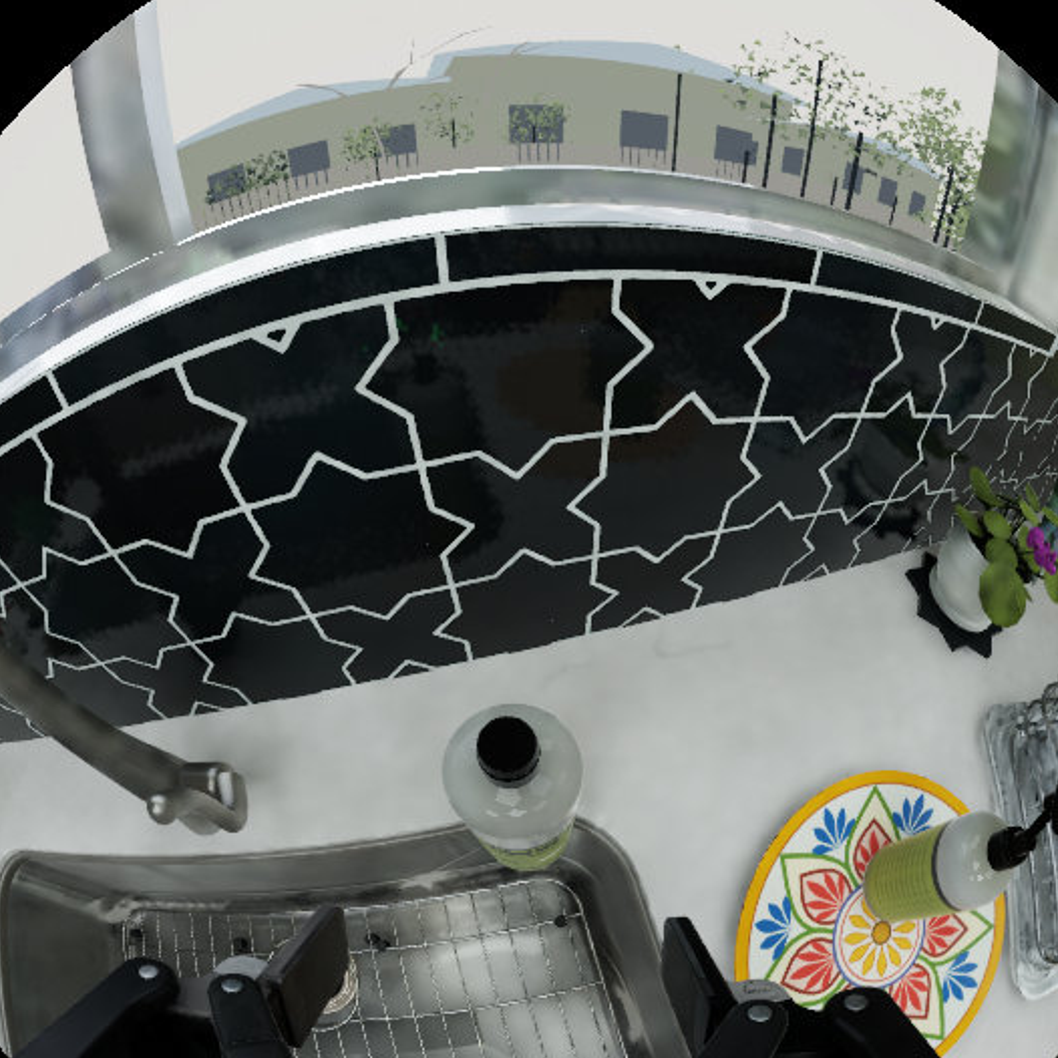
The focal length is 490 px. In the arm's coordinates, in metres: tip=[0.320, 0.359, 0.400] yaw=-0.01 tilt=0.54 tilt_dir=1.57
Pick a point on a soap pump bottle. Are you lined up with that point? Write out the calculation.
Soap pump bottle: pixel (958, 843)
Where the gripper would land: (536, 922)
Offset right in the image ≈ 0.264 m
Offset up in the image ≈ 0.005 m
Image right, in the arm's axes = (cos(yaw), sin(yaw)) = (cos(-0.01), sin(-0.01)) = (1.000, -0.010)
Image up, in the arm's axes = (-sin(yaw), cos(yaw)) = (0.010, 1.000)
Move = offset right · image right + offset up · image up = 0.264 · (1.000, -0.010) + 0.005 · (0.010, 1.000) = (0.264, 0.002) m
Goal = tip + move = (0.320, 0.359) + (0.264, 0.002) = (0.584, 0.361) m
Length of the move = √(0.264² + 0.002²) = 0.264 m
Lined up (within 0.02 m)? 0.264 ≥ 0.02, so no
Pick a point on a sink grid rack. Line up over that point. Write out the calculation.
Sink grid rack: pixel (568, 888)
Where the gripper would land: (536, 922)
Offset right in the image ≈ 0.037 m
Offset up in the image ≈ 0.042 m
Image right, in the arm's axes = (cos(yaw), sin(yaw)) = (cos(-0.01), sin(-0.01)) = (1.000, -0.010)
Image up, in the arm's axes = (-sin(yaw), cos(yaw)) = (0.010, 1.000)
Move = offset right · image right + offset up · image up = 0.037 · (1.000, -0.010) + 0.042 · (0.010, 1.000) = (0.037, 0.042) m
Goal = tip + move = (0.320, 0.359) + (0.037, 0.042) = (0.357, 0.401) m
Length of the move = √(0.037² + 0.042²) = 0.056 m
Lined up before the move (within 0.02 m)? 0.056 ≥ 0.02, so no
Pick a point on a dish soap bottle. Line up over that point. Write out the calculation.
Dish soap bottle: pixel (493, 811)
Where the gripper would land: (536, 922)
Offset right in the image ≈ -0.008 m
Offset up in the image ≈ 0.048 m
Image right, in the arm's axes = (cos(yaw), sin(yaw)) = (cos(-0.01), sin(-0.01)) = (1.000, -0.010)
Image up, in the arm's axes = (-sin(yaw), cos(yaw)) = (0.010, 1.000)
Move = offset right · image right + offset up · image up = -0.008 · (1.000, -0.010) + 0.048 · (0.010, 1.000) = (-0.008, 0.048) m
Goal = tip + move = (0.320, 0.359) + (-0.008, 0.048) = (0.312, 0.407) m
Length of the move = √((-0.008)² + 0.048²) = 0.049 m
Lined up before the move (within 0.02 m)? 0.049 ≥ 0.02, so no
